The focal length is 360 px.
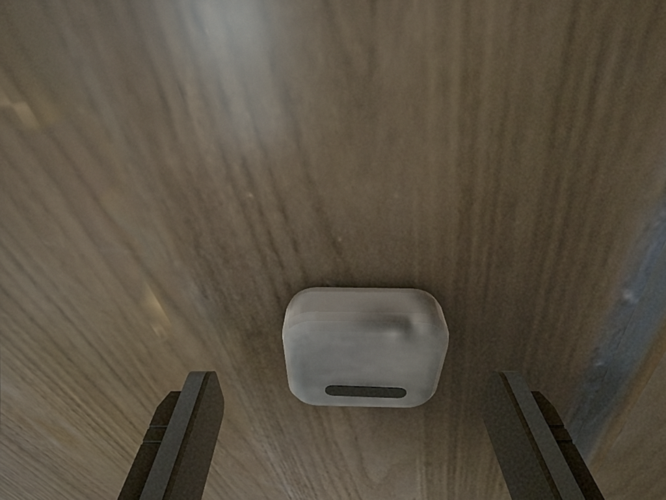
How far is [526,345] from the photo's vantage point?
137 mm

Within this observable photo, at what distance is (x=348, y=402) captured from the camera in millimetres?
124

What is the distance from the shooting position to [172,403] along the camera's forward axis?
0.10 metres

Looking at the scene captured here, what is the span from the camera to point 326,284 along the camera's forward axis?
0.401 feet

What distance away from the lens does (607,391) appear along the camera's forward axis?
152mm

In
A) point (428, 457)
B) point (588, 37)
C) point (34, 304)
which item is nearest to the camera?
point (588, 37)

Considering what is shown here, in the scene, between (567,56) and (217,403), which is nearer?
(567,56)

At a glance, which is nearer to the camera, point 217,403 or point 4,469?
point 217,403

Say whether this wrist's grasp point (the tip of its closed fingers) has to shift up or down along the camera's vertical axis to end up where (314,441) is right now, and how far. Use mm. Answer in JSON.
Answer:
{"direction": "down", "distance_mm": 57}

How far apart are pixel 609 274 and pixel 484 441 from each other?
4.26 inches

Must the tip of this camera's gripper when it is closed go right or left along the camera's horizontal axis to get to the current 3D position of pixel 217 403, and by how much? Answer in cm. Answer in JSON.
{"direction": "left", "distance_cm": 4.3}

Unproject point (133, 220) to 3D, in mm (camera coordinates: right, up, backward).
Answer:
(-61, 9, -109)

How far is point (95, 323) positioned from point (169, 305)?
33mm

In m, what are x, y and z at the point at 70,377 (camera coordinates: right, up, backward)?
(-0.116, -0.056, -0.157)

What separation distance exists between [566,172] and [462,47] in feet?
0.15

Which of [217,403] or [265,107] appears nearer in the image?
[265,107]

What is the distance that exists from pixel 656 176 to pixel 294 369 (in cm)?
11.7

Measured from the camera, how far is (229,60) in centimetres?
8.3

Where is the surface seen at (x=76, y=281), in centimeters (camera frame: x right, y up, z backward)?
(-8.9, -1.1, -12.5)

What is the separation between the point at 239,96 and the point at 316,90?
1.9 cm

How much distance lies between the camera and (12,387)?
0.534ft

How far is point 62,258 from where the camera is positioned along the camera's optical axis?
11.9 cm

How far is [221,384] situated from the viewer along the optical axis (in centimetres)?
15.7

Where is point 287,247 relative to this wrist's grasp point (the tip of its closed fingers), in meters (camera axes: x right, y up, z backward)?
(-0.021, 0.041, 0.006)

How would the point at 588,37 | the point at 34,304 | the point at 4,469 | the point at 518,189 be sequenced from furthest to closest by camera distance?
the point at 4,469, the point at 34,304, the point at 518,189, the point at 588,37

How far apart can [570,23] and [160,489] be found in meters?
0.14

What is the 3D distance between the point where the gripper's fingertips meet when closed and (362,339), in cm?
2.0
